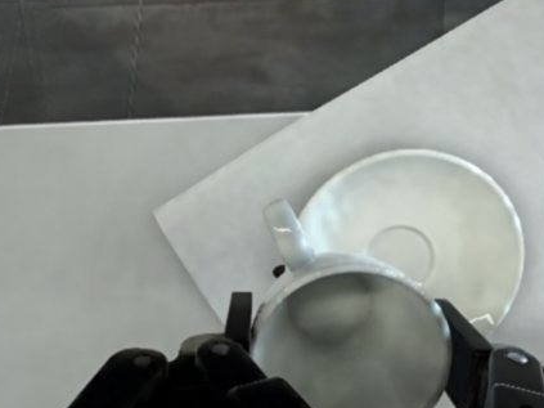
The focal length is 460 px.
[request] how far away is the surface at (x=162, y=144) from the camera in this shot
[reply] 235 millimetres
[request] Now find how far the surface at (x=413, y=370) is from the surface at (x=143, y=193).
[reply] 155 millimetres
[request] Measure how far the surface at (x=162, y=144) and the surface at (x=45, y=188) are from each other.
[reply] 65 millimetres
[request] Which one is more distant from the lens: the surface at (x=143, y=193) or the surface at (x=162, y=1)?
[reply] the surface at (x=162, y=1)
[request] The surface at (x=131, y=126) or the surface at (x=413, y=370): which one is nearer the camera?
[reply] the surface at (x=413, y=370)
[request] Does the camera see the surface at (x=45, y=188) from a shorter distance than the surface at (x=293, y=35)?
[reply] yes
